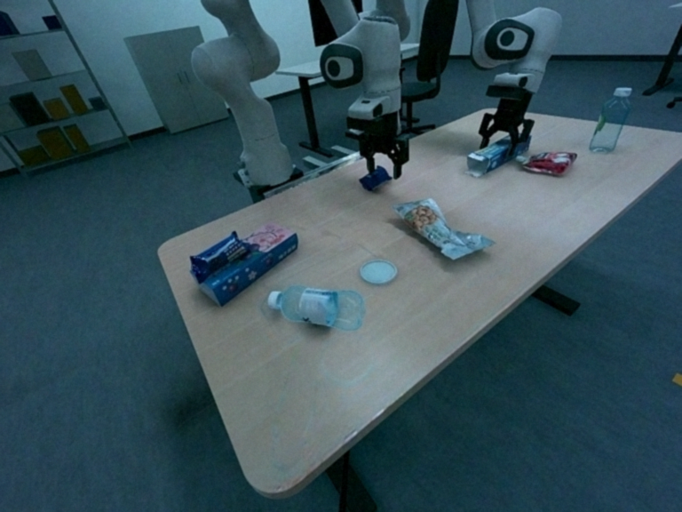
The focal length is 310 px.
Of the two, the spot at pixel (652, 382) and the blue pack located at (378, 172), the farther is the spot at pixel (652, 382).
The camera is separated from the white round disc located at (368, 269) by 63 centimeters.
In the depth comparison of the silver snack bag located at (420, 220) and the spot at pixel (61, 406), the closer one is the silver snack bag located at (420, 220).
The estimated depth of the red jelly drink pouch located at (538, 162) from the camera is 83 centimeters.
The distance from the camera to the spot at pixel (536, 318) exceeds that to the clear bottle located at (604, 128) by 46 centimeters.
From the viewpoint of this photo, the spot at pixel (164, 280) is 186 centimeters away.
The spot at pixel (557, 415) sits 101 centimeters from the camera.
